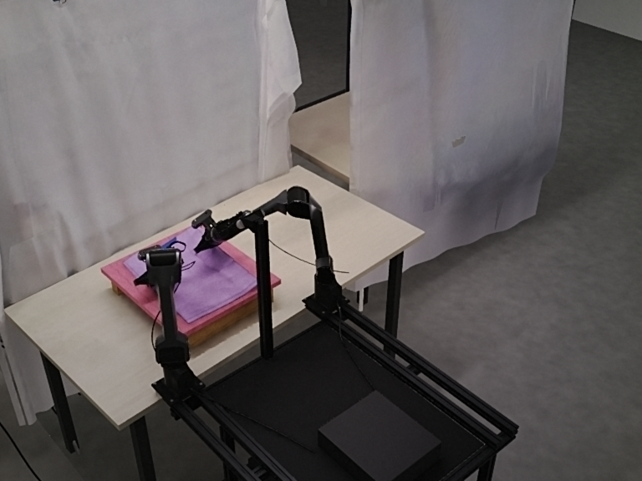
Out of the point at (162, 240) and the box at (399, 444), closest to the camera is the box at (399, 444).
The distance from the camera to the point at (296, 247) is 3.0 meters.
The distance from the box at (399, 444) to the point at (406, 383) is 0.3 meters.
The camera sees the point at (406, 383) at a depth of 2.5 meters.
